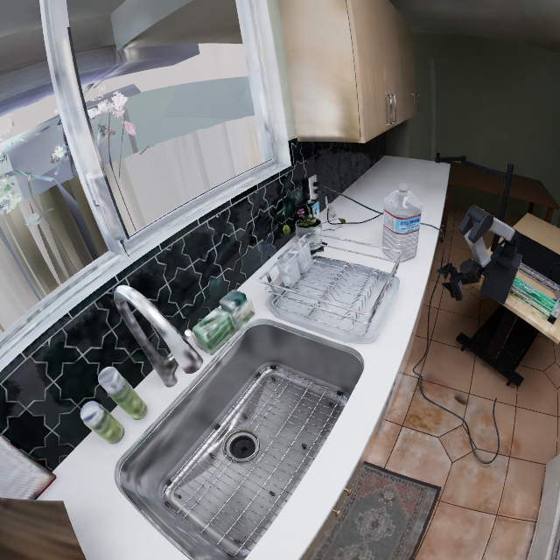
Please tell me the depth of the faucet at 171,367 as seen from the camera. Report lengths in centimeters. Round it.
75

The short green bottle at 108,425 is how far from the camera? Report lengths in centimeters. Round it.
58

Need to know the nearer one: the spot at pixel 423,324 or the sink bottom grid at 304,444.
sink bottom grid at 304,444

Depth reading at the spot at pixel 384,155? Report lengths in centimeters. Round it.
249

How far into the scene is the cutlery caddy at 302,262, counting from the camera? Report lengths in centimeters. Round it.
102

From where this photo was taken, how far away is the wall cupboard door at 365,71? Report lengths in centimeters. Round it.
92

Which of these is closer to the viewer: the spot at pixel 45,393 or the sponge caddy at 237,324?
spot at pixel 45,393

